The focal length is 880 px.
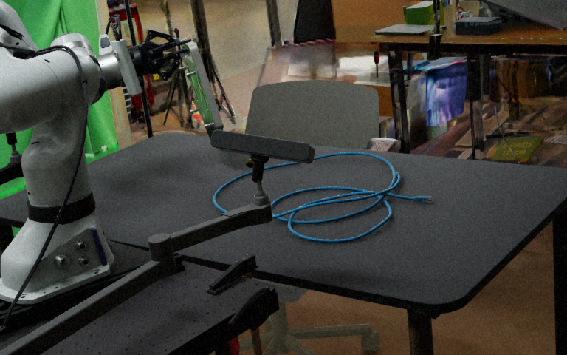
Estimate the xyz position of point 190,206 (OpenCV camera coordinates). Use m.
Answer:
(-0.215, 0.067, 2.021)

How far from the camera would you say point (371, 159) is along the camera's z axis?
2.19 metres

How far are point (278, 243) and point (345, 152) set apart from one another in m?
0.52

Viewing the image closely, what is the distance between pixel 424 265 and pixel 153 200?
77.8 cm

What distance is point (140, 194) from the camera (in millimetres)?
2145

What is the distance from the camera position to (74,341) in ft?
4.65

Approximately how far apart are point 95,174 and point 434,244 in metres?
1.06

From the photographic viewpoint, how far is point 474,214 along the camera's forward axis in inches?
69.56

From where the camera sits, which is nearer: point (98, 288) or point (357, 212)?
point (98, 288)

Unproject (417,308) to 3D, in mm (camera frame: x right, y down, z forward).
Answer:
(221, 215, 1449)

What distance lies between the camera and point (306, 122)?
276.0cm

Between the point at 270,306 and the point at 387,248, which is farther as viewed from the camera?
the point at 387,248

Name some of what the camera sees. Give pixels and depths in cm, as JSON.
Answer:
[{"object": "blue network cable", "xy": [396, 174], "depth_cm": 202.2}]

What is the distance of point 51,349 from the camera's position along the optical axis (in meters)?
1.40

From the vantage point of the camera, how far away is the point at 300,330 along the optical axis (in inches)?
104.33

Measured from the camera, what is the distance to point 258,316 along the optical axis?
58.53 inches

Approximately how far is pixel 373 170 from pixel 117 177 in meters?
0.68
